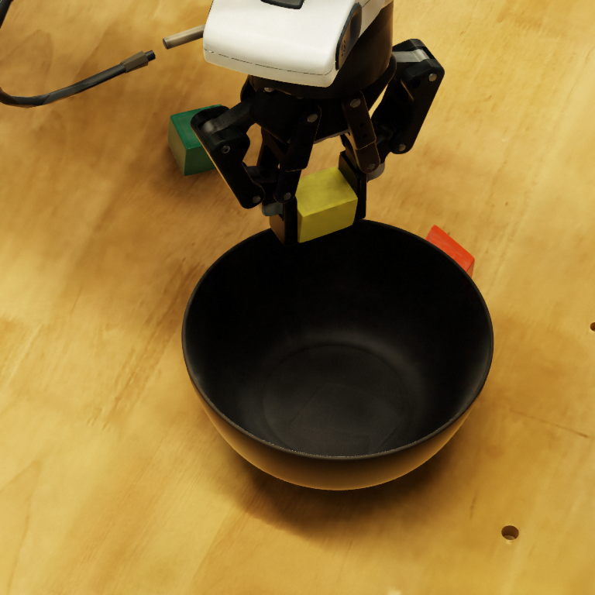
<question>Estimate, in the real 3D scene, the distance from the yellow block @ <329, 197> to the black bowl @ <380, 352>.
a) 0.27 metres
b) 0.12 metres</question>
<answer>b</answer>
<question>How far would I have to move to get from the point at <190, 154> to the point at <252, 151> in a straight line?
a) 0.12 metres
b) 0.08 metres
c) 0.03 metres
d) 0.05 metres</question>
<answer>d</answer>
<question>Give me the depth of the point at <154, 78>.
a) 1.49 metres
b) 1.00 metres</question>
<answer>a</answer>
